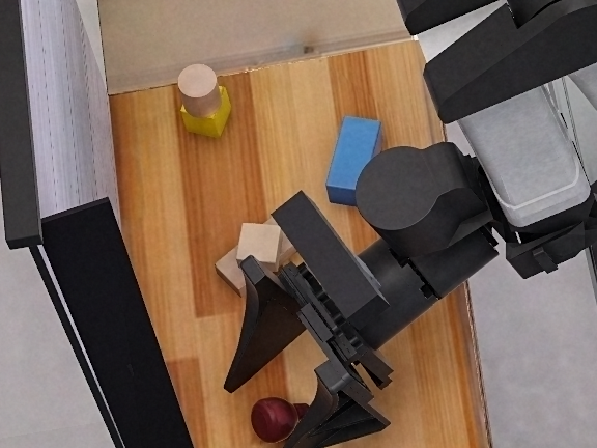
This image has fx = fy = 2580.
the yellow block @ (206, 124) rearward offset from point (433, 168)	0.27 m.
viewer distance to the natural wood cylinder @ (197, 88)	1.85 m.
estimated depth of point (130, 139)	1.90 m.
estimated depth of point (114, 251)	1.47 m.
